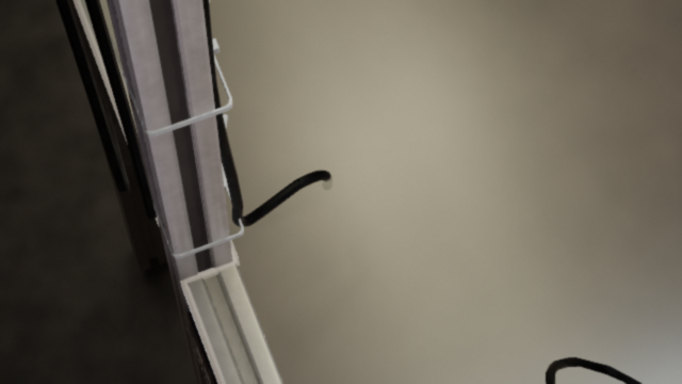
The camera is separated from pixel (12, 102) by 1.74 m.
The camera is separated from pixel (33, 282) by 1.67 m.
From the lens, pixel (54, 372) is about 1.64 m away.
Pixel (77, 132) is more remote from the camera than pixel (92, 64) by 0.51 m.
